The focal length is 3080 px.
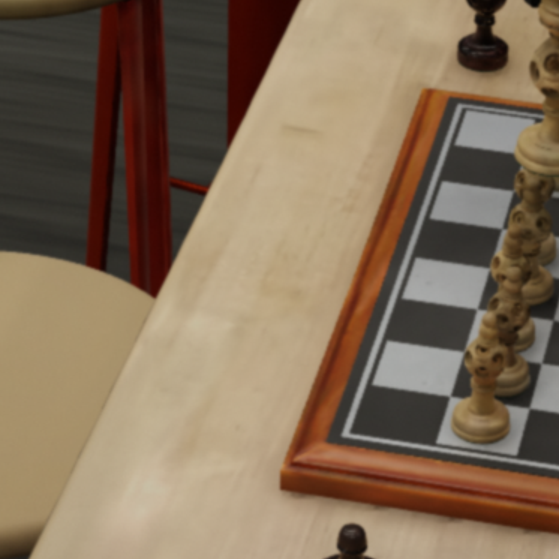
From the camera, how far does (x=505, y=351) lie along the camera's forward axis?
4.821ft

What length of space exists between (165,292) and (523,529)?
263 mm

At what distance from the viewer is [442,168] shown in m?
1.699

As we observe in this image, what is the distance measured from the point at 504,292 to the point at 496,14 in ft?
1.394

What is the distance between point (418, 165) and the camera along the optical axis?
1702mm

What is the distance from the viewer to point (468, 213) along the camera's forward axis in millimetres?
1661

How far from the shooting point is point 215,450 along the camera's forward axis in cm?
151.1

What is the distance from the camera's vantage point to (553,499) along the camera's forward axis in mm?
1459

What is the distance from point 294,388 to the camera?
1.556 m

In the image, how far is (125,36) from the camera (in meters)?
2.605

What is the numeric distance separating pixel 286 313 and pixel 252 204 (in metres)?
0.108

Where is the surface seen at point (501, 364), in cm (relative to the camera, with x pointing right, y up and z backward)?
(10.6, -4.1, -146.9)

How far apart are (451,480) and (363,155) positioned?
1.069ft

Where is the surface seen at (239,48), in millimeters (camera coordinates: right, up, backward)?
(-39, 221, -2940)

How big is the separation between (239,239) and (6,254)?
57.3 cm

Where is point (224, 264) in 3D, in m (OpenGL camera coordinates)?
(-0.030, 0.008, -1.649)

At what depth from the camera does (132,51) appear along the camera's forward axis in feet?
8.577
